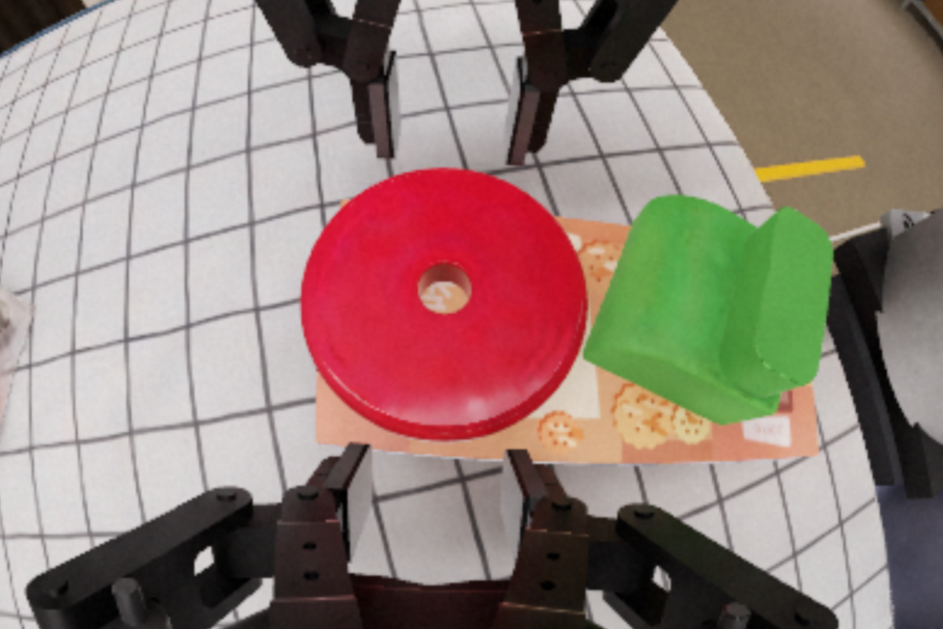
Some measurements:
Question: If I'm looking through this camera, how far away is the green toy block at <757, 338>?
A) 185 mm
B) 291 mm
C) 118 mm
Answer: C

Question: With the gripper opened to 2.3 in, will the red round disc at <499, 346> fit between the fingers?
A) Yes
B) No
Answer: B

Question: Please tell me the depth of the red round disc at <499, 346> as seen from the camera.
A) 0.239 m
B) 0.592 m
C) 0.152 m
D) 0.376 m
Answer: C

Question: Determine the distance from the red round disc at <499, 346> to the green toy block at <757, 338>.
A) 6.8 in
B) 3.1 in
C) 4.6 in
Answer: B

